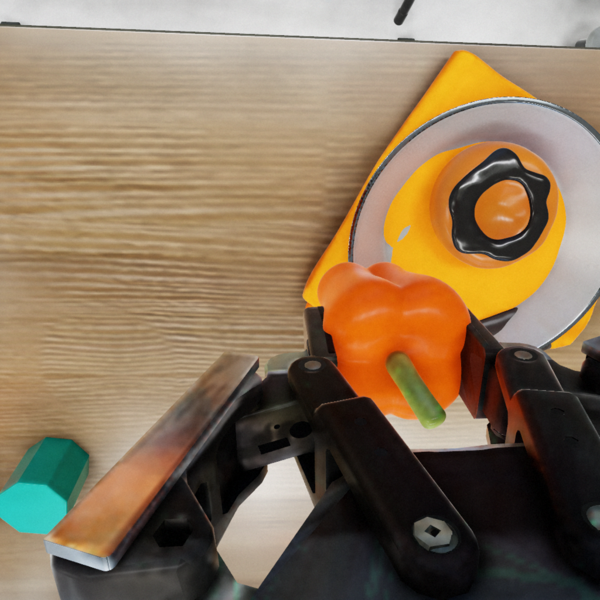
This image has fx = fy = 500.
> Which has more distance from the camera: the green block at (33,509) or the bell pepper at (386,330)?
The green block.
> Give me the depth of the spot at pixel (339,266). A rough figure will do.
18 centimeters.
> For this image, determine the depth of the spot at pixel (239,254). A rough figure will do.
28 centimeters.
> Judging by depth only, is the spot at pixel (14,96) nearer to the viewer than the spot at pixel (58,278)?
Yes.
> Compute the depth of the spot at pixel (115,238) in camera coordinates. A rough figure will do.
27 centimeters.
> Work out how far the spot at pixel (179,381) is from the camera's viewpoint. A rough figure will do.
31 centimeters.
